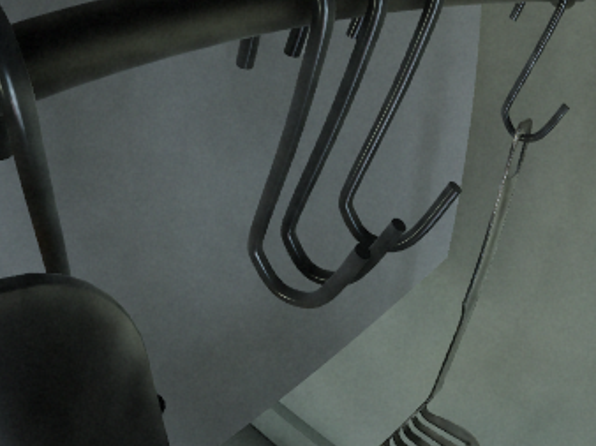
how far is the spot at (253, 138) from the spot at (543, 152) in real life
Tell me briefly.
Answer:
Roughly 220 mm in a straight line.
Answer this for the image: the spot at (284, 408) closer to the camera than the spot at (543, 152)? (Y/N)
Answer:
N.
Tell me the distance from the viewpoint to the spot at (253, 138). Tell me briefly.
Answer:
175 mm, roughly.
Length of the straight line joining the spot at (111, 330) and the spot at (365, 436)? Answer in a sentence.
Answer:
That's roughly 621 mm.
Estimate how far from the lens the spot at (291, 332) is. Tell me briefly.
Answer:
About 247 mm.
